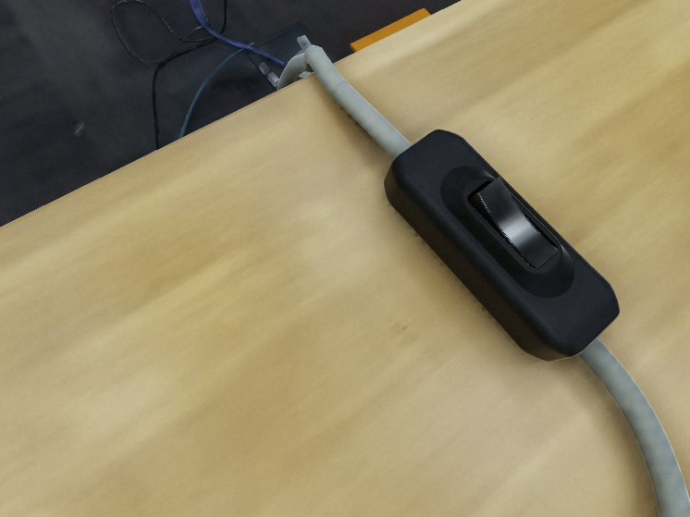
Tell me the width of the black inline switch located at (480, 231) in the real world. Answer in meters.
The width across the black inline switch located at (480, 231) works out to 0.025 metres.
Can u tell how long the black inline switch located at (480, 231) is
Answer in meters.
The longest visible dimension of the black inline switch located at (480, 231) is 0.060 metres.
